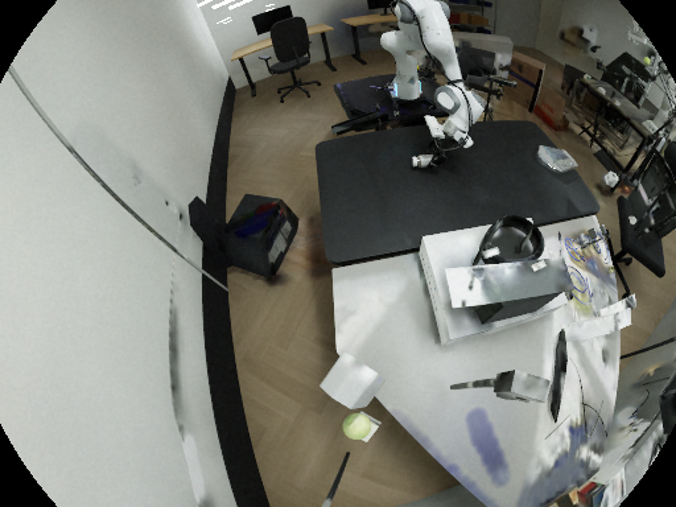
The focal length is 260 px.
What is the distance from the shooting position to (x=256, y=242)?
4.934ft

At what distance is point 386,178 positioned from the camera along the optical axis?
3.322 feet

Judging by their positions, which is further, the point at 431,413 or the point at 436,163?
the point at 436,163

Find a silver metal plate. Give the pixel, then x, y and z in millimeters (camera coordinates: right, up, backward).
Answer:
(556, 164), at (1056, 430, -894)

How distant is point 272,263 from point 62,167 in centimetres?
133.5

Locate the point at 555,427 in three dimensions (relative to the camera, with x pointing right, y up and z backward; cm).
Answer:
(66.8, -53.4, -47.1)

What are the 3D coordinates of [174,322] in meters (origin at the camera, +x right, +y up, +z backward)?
(-0.783, -0.333, -1.052)

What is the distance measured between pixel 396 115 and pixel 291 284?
121.1 centimetres

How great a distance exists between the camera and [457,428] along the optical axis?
0.562m

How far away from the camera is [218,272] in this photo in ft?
5.511

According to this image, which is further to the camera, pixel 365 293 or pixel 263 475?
pixel 263 475

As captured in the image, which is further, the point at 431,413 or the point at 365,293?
the point at 365,293

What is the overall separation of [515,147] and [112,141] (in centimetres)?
195.4

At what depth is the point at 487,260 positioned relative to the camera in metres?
0.653

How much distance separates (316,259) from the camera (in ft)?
5.720

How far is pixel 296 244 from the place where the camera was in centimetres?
183.0

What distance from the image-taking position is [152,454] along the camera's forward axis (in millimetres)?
560

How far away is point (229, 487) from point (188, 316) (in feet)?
3.013
